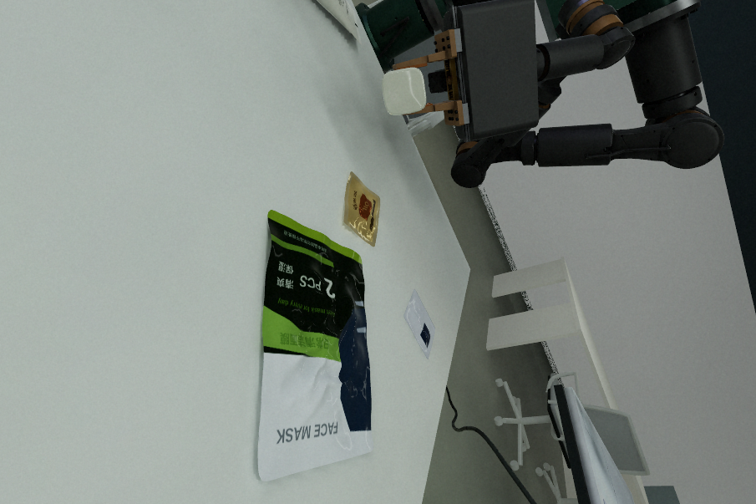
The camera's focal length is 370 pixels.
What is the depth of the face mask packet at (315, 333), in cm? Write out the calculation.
Physical span ≈ 16.3 cm
Edge pixels: (315, 230), (315, 467)
Apparent span = 467 - 230 = 237 px
Depth = focal length · physical span / apparent span = 370 · 16.3 / 237 = 25.4 cm
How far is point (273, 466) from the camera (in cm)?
20.4
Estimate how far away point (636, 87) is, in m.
0.658
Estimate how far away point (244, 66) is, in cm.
29.5
